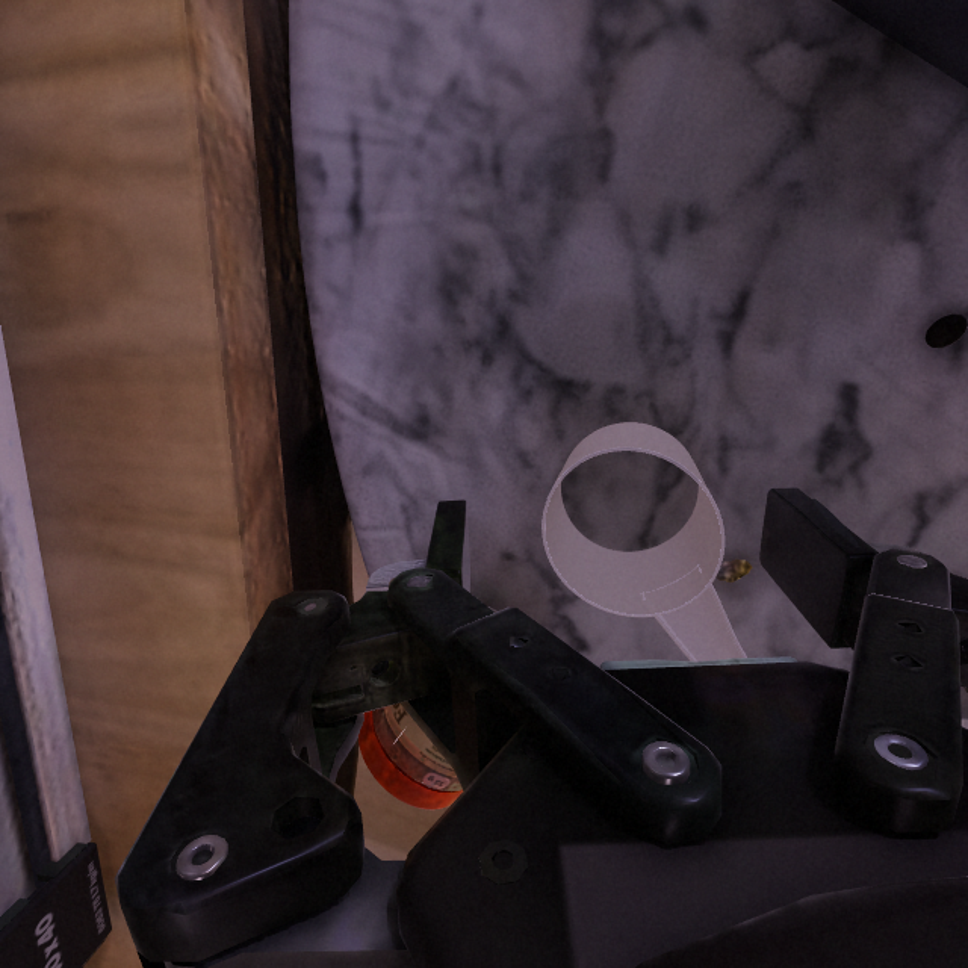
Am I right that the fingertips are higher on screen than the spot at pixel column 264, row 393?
No.
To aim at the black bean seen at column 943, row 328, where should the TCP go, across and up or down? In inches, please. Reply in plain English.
Pointing the fingers straight at the black bean seen at column 943, row 328 calls for a shift of 3.7 in right and 1.8 in up.
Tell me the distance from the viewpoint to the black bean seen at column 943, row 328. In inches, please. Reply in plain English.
The black bean seen at column 943, row 328 sits 6.9 in from the camera.
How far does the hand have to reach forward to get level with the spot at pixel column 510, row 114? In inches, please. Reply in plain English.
The forward offset of the spot at pixel column 510, row 114 from the gripper's fingertips along the gripper's pointing direction is 2.5 in.
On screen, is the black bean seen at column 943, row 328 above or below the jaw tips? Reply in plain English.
In the camera image, the black bean seen at column 943, row 328 is above the jaw tips.
